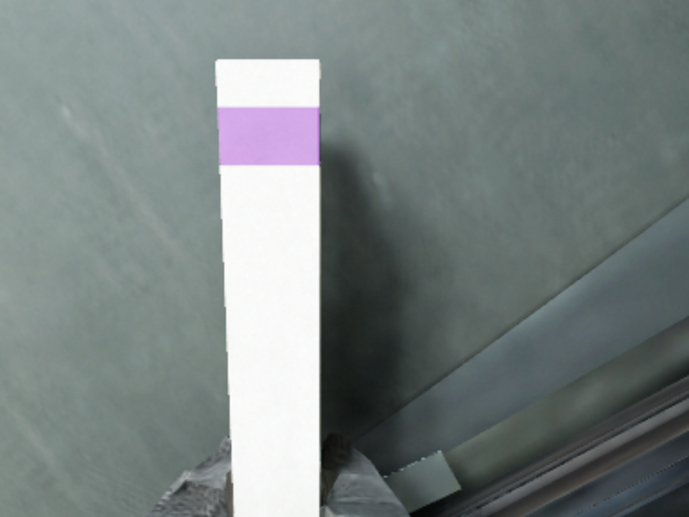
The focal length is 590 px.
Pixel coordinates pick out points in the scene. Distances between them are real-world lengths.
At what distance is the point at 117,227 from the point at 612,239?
128mm

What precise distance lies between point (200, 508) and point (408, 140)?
0.098 metres

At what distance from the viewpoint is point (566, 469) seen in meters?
0.164

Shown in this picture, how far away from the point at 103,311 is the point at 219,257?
35 mm

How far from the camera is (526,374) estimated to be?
0.540 ft

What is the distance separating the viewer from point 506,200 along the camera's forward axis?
154 mm

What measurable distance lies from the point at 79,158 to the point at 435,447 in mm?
123

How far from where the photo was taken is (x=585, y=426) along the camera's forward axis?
16.9 cm

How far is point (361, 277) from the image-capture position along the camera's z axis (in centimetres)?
15.6

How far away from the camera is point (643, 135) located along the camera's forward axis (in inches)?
5.98

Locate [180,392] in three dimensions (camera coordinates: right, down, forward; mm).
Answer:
(-46, 37, 161)

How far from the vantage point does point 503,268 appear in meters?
0.157

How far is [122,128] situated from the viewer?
0.482 feet

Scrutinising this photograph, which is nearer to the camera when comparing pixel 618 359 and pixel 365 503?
pixel 365 503

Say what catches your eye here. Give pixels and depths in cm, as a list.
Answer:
- paper ream (279,451): 9.2 cm

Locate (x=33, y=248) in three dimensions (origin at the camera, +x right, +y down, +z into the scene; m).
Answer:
(-0.081, -0.002, 0.152)

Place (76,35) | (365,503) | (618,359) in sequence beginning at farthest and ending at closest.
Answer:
(618,359) → (76,35) → (365,503)

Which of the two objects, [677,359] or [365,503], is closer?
[365,503]
